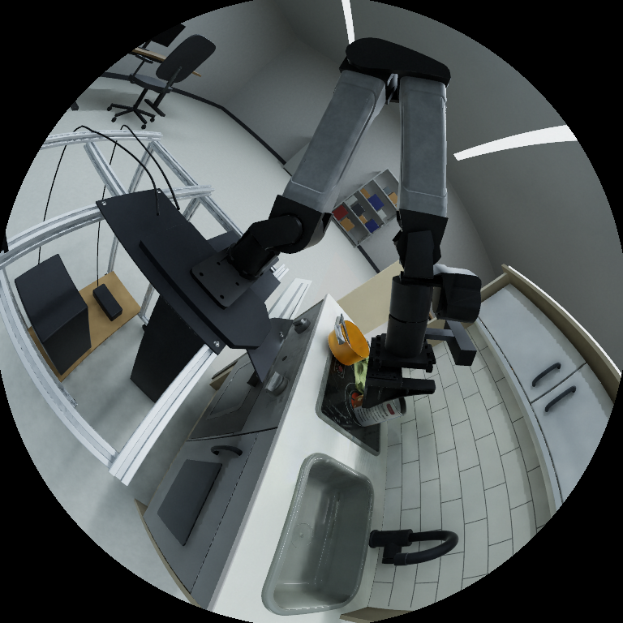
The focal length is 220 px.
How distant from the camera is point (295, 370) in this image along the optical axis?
36.1 cm

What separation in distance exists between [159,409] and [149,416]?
1.3 centimetres

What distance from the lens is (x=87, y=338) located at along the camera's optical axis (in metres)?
0.396

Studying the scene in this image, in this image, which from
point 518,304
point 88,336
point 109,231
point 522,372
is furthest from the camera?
point 109,231

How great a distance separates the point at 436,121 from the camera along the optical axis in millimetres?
151

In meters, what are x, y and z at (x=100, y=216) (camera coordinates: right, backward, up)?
(-0.287, -0.177, 0.129)

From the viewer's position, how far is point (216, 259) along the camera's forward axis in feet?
0.922

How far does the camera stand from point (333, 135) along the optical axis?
0.197m

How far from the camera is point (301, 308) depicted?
1.759 meters

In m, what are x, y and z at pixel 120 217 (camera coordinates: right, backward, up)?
(-0.253, -0.191, 0.124)

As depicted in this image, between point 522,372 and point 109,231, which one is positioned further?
point 109,231

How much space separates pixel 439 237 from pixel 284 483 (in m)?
0.327

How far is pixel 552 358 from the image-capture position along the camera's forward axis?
0.194m

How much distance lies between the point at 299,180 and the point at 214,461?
440 mm

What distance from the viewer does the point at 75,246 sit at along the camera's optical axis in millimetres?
538

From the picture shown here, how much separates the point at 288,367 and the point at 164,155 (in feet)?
1.924

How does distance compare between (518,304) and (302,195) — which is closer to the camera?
(302,195)
